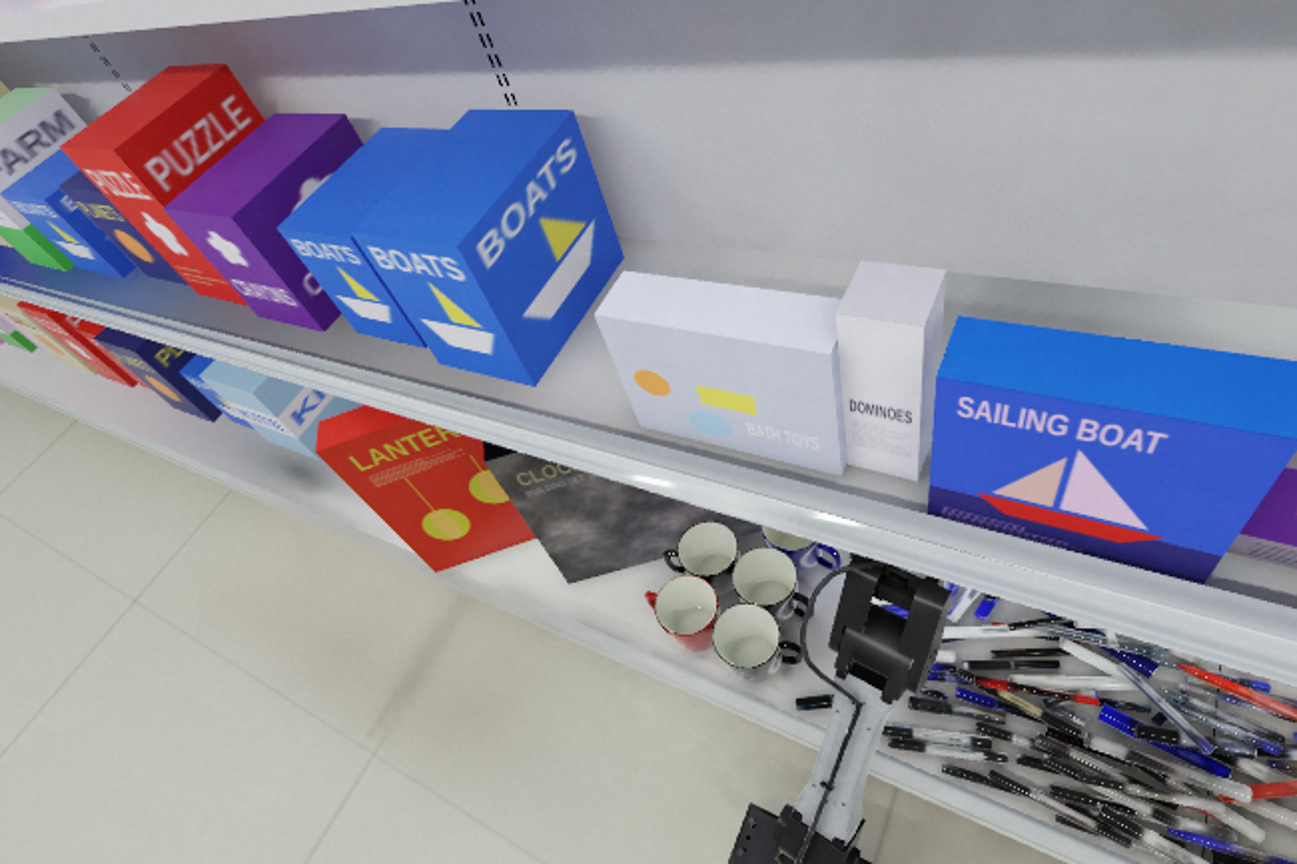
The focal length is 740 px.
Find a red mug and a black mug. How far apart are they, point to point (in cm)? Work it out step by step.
Red mug: at (693, 629), depth ≈ 113.5 cm
Black mug: at (751, 639), depth ≈ 109.9 cm
Offset across the image ≈ 8.2 cm
Depth offset = 113.5 − 109.9 = 3.6 cm
Distance = √(offset across the image² + depth offset²) = √(8.2² + 3.6²) = 9.0 cm
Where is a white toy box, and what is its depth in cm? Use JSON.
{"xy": [777, 408], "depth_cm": 66.1}
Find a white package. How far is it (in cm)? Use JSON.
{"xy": [878, 348], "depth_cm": 56.3}
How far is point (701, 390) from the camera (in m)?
0.695
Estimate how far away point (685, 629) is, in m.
1.138
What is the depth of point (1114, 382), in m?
0.469
